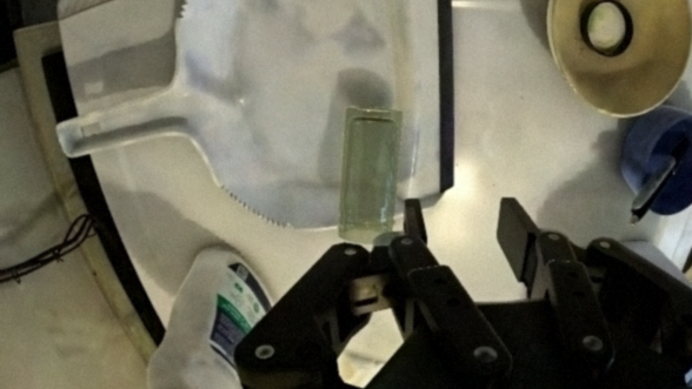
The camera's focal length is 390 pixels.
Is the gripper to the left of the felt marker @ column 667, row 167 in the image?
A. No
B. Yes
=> B
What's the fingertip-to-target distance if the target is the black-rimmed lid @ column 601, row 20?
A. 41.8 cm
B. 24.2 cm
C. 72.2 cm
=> B
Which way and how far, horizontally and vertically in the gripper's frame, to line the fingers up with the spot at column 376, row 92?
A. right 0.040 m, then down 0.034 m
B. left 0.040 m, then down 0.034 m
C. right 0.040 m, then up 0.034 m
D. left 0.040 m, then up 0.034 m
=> D
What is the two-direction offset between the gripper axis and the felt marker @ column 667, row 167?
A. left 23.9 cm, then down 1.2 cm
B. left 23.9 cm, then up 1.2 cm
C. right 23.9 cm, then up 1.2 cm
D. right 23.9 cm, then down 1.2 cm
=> D
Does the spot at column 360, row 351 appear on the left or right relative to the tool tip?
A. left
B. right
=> A
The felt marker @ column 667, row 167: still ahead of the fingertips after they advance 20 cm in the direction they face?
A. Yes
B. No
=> B
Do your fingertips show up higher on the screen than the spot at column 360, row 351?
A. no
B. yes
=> B
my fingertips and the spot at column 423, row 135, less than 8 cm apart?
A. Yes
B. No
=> B
